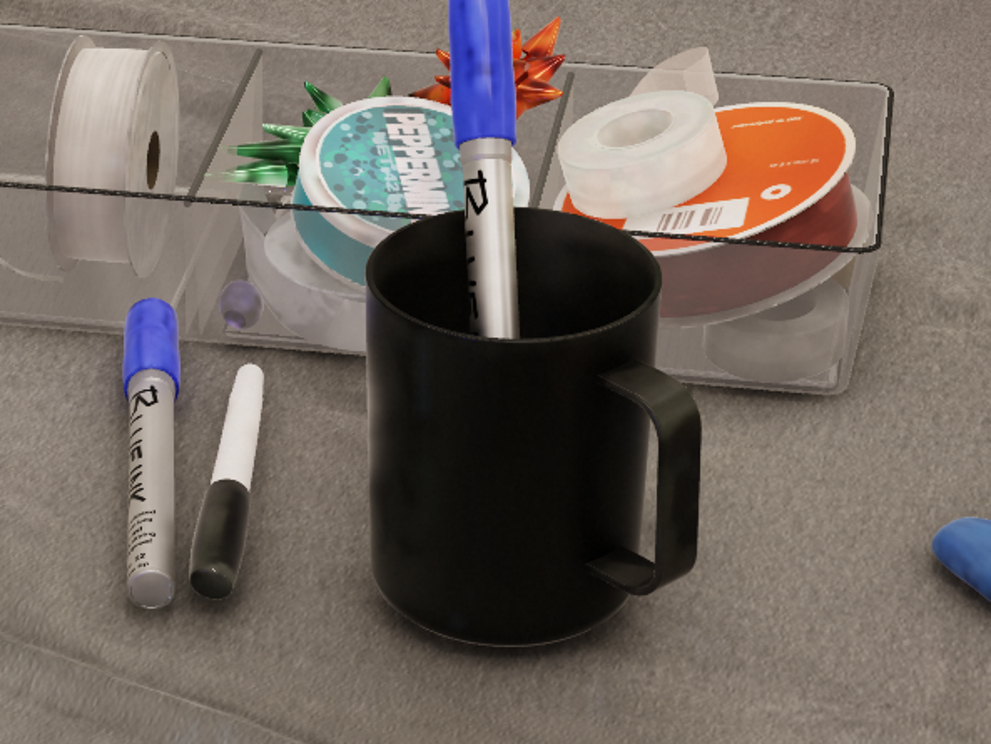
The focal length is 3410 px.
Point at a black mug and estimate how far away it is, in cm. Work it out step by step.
Position in the image: (485, 422)
Edges: (530, 207), (538, 644)
Size in the image = sqrt((538 - 530)**2 + (644 - 207)**2) = 437 px
Real size ~ 12.7 cm
Depth = focal length * real size / size in the image = 3410 * 12.7 / 437 = 99.1 cm
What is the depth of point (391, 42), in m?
1.349
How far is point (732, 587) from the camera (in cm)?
100.6
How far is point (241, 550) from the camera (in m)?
1.005
